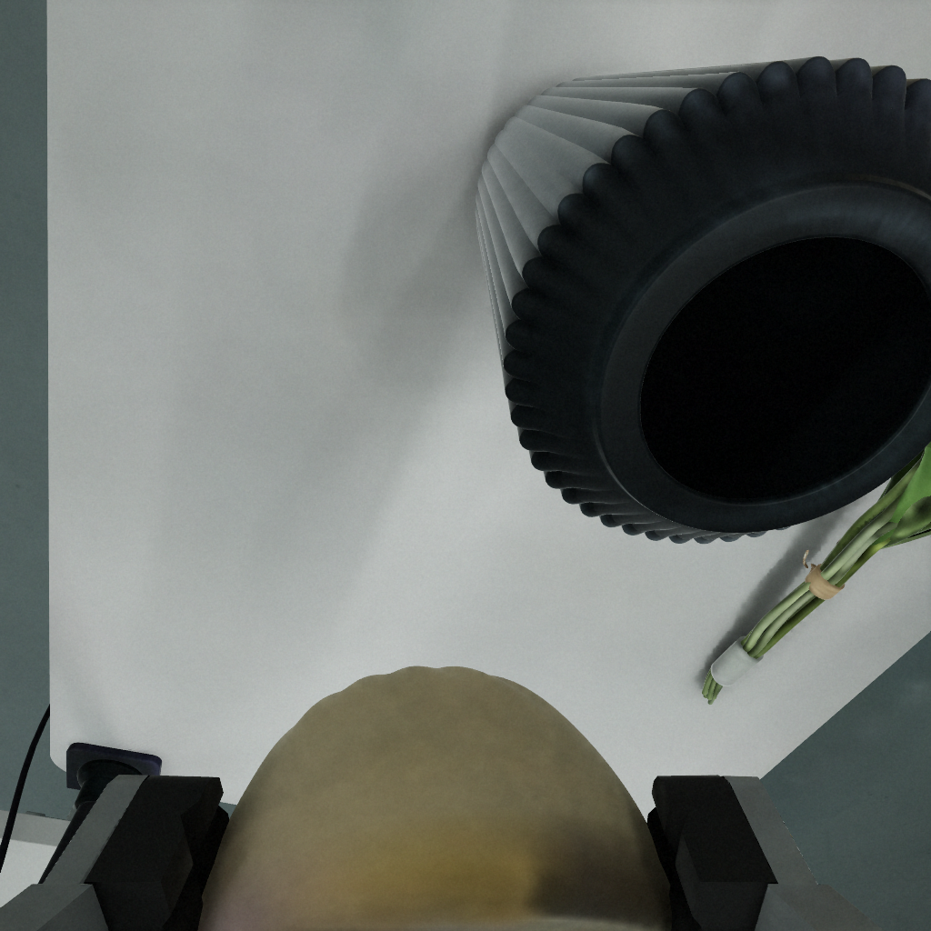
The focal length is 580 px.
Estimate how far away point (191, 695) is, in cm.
45.6
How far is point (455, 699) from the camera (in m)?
0.09
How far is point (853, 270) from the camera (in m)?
0.15
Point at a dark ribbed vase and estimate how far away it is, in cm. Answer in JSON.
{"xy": [688, 281], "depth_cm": 9.3}
